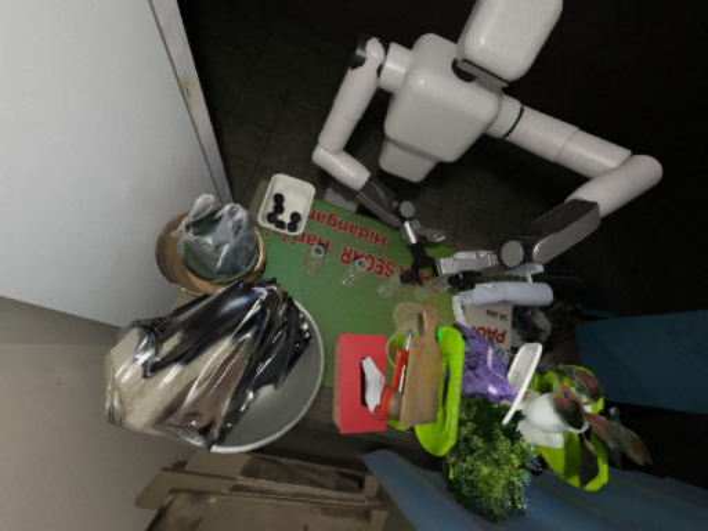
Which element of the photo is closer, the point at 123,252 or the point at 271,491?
the point at 271,491

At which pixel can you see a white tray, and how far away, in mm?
(303, 195), 1082 mm

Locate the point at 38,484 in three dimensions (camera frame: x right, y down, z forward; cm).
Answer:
(-40.1, 27.8, 35.6)

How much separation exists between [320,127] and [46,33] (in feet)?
6.096

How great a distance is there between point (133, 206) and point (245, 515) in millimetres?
678

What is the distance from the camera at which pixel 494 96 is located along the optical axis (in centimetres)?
69.2

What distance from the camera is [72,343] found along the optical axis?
21.29 inches

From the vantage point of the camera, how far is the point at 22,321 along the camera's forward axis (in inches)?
18.04

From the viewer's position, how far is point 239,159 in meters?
1.843

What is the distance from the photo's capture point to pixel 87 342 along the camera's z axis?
0.588 metres

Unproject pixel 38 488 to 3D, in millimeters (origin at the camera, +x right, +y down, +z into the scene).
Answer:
(-398, 282, 353)

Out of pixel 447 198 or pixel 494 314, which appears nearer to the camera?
pixel 494 314

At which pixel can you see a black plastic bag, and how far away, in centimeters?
(216, 364), 42.7 centimeters

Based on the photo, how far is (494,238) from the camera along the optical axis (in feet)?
7.231

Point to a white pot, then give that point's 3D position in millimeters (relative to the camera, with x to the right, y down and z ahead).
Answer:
(549, 412), at (462, 348, 662)

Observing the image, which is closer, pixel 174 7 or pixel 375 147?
pixel 174 7

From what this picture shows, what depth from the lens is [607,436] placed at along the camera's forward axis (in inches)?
22.25

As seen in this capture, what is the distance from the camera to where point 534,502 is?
2.053 ft

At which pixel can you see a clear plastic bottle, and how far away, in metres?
[440,284], 0.929 metres

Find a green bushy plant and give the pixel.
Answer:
[476, 463]

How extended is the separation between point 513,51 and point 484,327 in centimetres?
91.4

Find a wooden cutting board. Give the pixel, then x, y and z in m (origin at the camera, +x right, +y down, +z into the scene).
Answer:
(425, 382), at (0.158, 0.258, 0.620)

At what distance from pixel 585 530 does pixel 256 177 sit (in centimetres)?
200.5
